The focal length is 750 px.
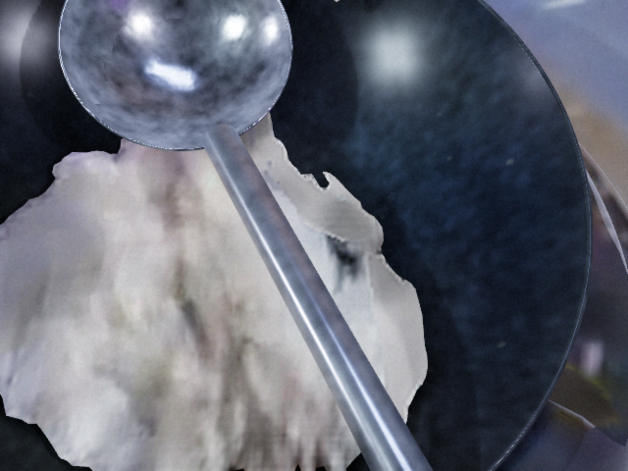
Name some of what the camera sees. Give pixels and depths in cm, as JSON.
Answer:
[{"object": "long silver metal ladle", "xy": [150, 83], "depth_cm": 43.8}]

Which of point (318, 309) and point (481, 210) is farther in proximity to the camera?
point (481, 210)

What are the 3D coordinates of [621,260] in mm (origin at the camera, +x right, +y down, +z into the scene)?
(163, 13, 397)

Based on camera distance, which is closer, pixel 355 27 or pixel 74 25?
pixel 74 25

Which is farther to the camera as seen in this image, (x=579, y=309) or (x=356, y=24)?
(x=356, y=24)

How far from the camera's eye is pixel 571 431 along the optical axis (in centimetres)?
31.8

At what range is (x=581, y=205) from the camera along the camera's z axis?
362 mm

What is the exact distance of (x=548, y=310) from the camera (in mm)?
349

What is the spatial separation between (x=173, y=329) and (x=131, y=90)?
0.460ft

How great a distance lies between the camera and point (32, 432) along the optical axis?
350 millimetres

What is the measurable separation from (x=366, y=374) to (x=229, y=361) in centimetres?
10.4

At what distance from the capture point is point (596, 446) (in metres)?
0.33

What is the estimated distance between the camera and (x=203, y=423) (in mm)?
367

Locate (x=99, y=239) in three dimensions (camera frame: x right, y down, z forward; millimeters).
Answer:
(-122, 2, 426)

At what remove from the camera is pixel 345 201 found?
0.41 metres

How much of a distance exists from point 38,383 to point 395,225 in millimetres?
208

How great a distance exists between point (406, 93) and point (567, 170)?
11.3 cm

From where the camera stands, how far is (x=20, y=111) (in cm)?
43.2
